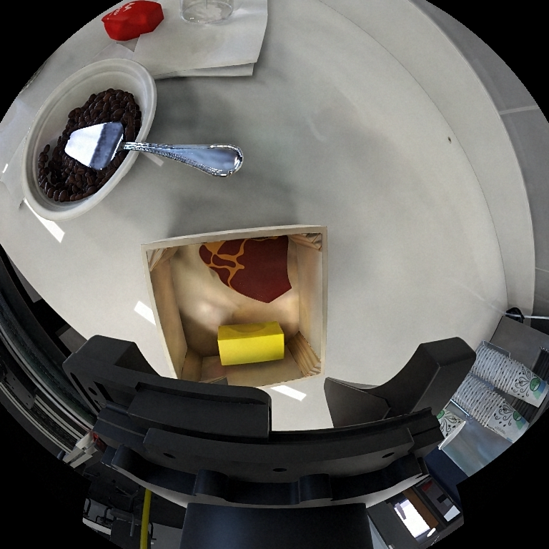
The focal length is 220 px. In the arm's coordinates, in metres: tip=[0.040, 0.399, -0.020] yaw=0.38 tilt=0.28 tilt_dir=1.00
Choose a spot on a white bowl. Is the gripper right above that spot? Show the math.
White bowl: at (138, 86)
Spot straight below the gripper: (264, 351)
Gap right in the image ≈ -0.113 m
Gap up in the image ≈ 0.243 m
Image right, in the arm's axes = (cos(yaw), sin(yaw)) = (cos(0.38), sin(0.38)) = (0.929, 0.371)
Image up, in the arm's axes = (-sin(yaw), cos(yaw)) = (-0.371, 0.929)
Move = gap right · image right + gap up · image up = -0.113 · (0.929, 0.371) + 0.243 · (-0.371, 0.929) = (-0.195, 0.184) m
New position = tip + move = (0.040, 0.399) + (-0.195, 0.184) = (-0.155, 0.583) m
Length of the move = √((-0.195)² + 0.184²) = 0.268 m
Lined up (within 0.02 m)? 0.268 ≥ 0.02, so no
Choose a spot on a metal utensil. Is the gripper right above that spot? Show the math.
Metal utensil: at (90, 143)
Spot straight below the gripper: (264, 351)
Gap right in the image ≈ -0.162 m
Gap up in the image ≈ 0.201 m
Image right, in the arm's axes = (cos(yaw), sin(yaw)) = (cos(0.38), sin(0.38)) = (0.929, 0.371)
Image up, in the arm's axes = (-sin(yaw), cos(yaw)) = (-0.371, 0.929)
Move = gap right · image right + gap up · image up = -0.162 · (0.929, 0.371) + 0.201 · (-0.371, 0.929) = (-0.225, 0.127) m
New position = tip + move = (0.040, 0.399) + (-0.225, 0.127) = (-0.185, 0.526) m
Length of the move = √((-0.225)² + 0.127²) = 0.258 m
Lined up (within 0.02 m)? 0.258 ≥ 0.02, so no
